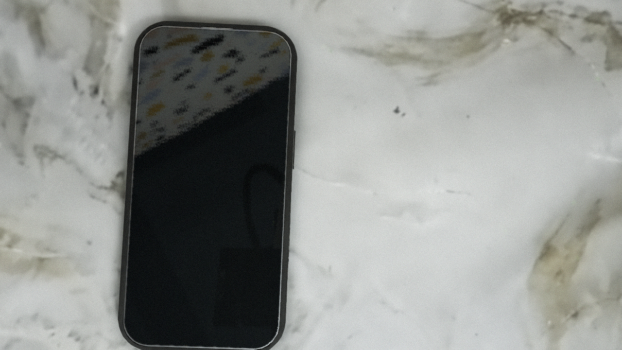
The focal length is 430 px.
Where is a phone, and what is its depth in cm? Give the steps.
Location: (229, 253)
Edge pixels: (200, 347), (214, 27)
Size in the image = sqrt((214 - 200)^2 + (347 - 27)^2) = 320 px
Actual size ≈ 14.6 cm
Depth = focal length * actual size / size in the image = 430 * 14.6 / 320 = 19.6 cm
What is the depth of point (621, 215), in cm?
21.1
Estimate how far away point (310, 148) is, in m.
0.208
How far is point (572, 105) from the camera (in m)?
0.213
